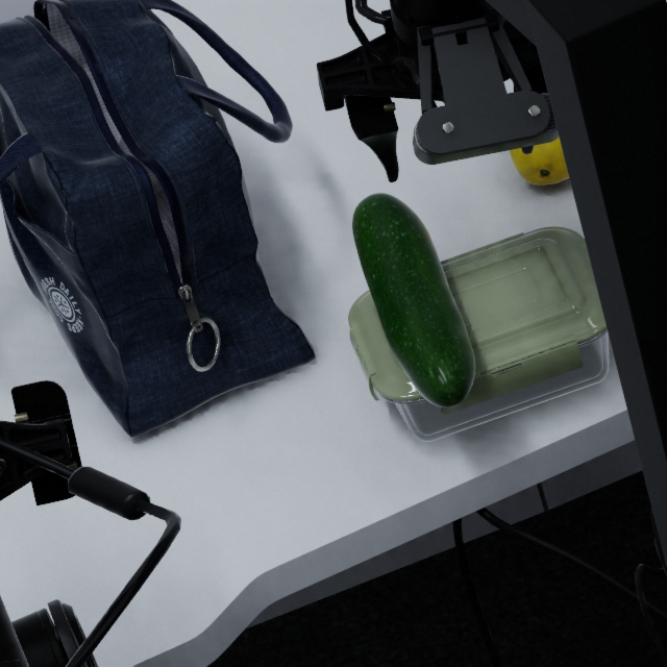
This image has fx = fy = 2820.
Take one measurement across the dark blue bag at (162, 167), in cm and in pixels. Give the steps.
Real size ≈ 19.8 cm
Opposite edges: (42, 304), (252, 66)
Size in the image = √((252 - 42)² + (304 - 66)²) = 317 px
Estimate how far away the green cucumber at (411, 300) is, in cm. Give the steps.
Real size ≈ 4.2 cm
Opposite edges: (378, 313), (449, 286)
Size in the image = √((449 - 378)² + (313 - 286)²) = 76 px
Depth = focal length × real size / size in the image = 2820 × 4.2 / 76 = 155.8 cm
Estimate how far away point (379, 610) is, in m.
2.494
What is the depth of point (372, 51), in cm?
147.8
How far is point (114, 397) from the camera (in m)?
1.674
